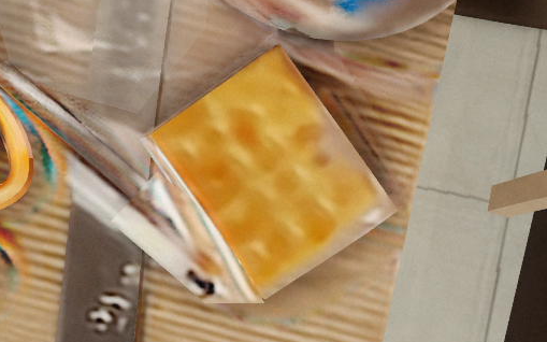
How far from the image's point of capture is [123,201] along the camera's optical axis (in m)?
0.304

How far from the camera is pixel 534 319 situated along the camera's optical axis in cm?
100.1

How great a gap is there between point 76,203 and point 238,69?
0.076 meters

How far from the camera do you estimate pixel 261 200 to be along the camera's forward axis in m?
0.292

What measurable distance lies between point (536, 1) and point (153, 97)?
2.866 feet

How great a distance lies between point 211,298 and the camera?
28.7cm

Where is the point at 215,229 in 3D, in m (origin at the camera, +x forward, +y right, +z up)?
(0.291, -0.020, -0.020)

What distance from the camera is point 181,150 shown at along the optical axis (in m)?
0.292

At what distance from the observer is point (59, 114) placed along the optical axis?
301 millimetres

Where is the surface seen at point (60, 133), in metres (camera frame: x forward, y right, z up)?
(0.302, -0.074, 0.013)

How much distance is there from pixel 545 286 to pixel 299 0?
802mm

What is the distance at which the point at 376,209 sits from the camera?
296mm

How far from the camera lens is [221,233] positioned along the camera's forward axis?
11.37 inches

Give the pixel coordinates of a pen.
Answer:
(108,158)

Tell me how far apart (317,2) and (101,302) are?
0.420ft
